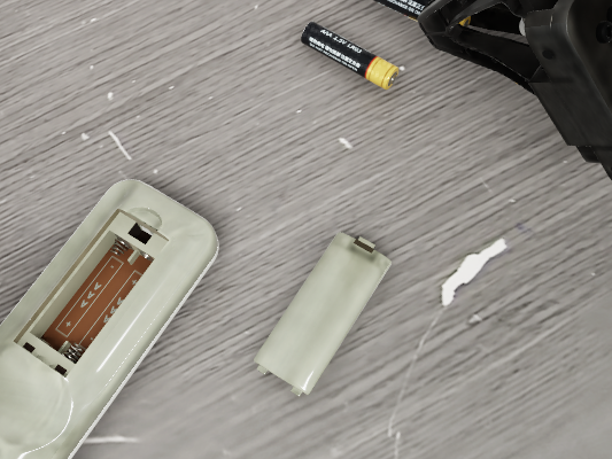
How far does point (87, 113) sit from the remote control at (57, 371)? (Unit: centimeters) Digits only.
11.7
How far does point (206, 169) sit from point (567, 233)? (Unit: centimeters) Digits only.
14.4
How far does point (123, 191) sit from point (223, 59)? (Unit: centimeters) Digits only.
7.9
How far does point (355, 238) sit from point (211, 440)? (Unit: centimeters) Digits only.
9.3
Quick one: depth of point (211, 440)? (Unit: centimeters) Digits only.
28.2
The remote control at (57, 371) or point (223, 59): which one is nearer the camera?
remote control at (57, 371)
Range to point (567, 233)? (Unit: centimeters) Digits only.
30.6
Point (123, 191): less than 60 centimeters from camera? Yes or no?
yes
